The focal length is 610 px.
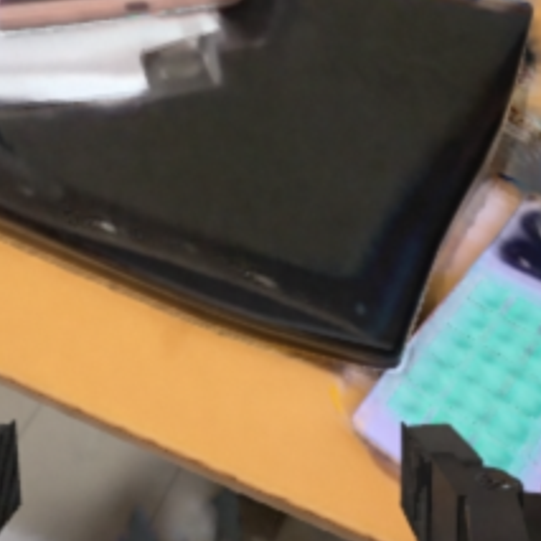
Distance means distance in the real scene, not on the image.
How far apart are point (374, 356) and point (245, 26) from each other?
0.711ft

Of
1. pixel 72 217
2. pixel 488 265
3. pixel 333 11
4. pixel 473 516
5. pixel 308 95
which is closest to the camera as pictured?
pixel 473 516

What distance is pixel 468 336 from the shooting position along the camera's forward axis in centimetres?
26.4

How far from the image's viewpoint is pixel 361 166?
30.3cm

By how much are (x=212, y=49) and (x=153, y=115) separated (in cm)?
5.7

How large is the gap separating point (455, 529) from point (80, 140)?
0.973 feet

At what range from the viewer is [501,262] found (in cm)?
28.0

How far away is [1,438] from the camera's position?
0.11m

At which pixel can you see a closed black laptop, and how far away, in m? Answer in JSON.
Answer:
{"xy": [240, 156], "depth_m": 0.318}

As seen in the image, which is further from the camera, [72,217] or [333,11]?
[333,11]

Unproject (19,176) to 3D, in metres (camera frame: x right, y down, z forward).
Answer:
(-0.135, -0.050, 0.324)

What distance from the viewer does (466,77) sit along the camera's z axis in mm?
315

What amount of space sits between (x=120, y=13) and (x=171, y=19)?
3.4cm

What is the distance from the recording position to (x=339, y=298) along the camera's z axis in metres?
0.27

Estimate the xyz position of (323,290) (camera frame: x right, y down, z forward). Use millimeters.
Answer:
(23, 9, 271)

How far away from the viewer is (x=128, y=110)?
0.34 m

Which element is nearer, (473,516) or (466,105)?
(473,516)

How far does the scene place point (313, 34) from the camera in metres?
0.35
